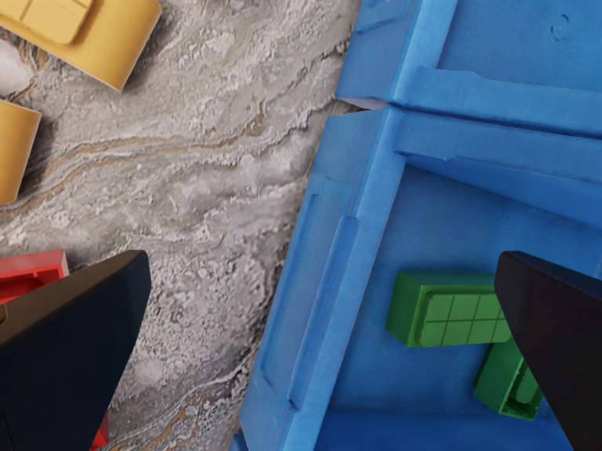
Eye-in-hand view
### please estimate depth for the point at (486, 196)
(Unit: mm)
The point at (486, 196) sits about 245 millimeters away.

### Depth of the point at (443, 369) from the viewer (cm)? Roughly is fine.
26 centimeters, roughly.

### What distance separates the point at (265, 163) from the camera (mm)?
Looks like 198 millimeters.

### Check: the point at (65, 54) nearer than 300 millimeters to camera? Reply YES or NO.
YES

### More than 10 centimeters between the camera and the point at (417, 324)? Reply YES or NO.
YES

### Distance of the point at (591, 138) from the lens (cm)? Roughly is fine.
The camera is 12 centimeters from the point at (591, 138).

